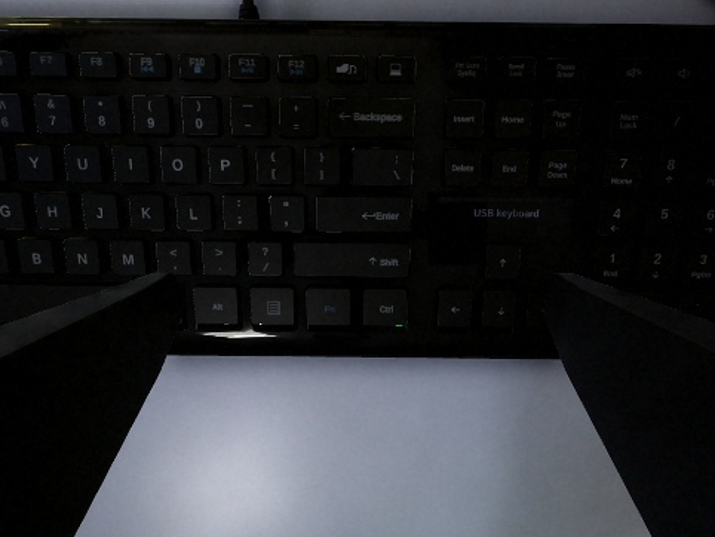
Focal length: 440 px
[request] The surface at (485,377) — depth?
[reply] Somewhere near 21 centimetres.
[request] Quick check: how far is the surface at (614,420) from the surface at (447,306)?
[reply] I get 11 centimetres.
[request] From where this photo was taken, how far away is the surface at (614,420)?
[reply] About 7 centimetres from the camera.
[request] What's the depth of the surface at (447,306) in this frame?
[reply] Depth: 19 centimetres.
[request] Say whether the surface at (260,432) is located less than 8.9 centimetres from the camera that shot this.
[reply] No.
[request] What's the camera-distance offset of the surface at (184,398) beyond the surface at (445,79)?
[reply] Approximately 4 centimetres.
